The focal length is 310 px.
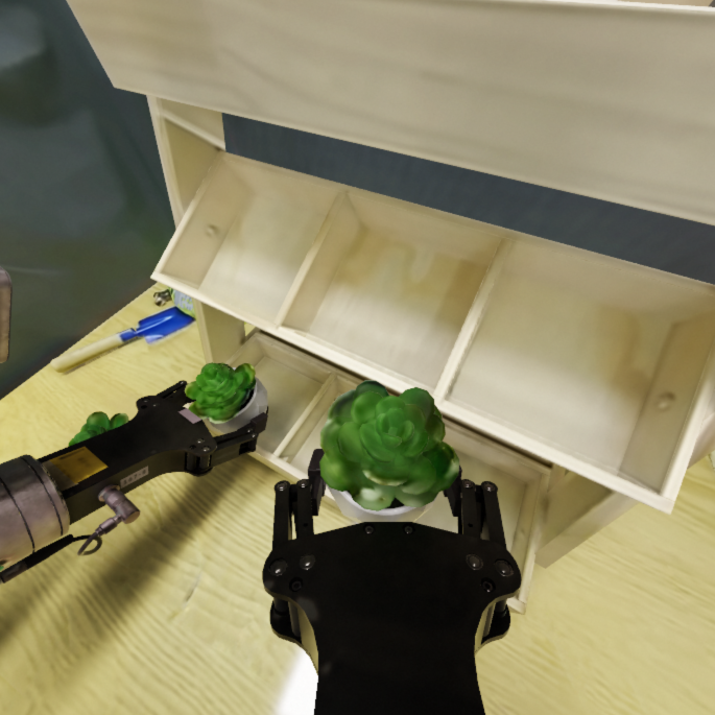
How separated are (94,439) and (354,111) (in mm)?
276

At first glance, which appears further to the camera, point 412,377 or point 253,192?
point 253,192

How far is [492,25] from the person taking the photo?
0.095 m

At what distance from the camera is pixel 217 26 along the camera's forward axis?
0.141m

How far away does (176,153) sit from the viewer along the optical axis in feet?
0.834

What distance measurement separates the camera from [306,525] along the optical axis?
5.23 inches

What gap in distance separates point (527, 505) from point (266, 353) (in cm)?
37.5

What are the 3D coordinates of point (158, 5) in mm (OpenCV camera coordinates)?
(-94, -167, 148)

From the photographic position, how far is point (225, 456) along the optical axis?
27.3 centimetres

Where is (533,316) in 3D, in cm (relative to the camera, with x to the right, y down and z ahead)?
(13.6, -3.1, 22.9)

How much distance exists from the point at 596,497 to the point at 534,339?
12.4 centimetres

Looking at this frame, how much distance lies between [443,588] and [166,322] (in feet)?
1.801

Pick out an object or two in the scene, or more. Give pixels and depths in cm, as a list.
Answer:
- blue toy shovel (162, 326): 51.0 cm
- green succulent (239, 387): 29.6 cm

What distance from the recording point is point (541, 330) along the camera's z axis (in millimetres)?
226

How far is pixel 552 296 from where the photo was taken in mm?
228

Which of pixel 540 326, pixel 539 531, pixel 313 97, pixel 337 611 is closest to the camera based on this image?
pixel 337 611

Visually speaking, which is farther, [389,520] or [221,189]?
[221,189]

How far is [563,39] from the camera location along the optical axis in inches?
3.50
